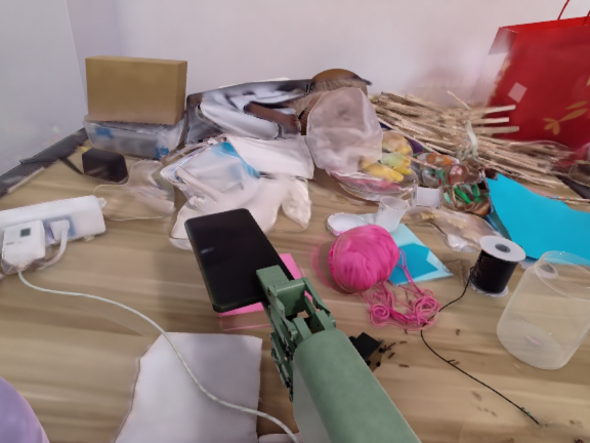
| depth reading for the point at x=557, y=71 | 82.7 cm |
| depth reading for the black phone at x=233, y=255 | 39.4 cm |
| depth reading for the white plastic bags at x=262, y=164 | 68.7 cm |
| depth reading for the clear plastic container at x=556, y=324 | 38.8 cm |
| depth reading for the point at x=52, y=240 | 52.8 cm |
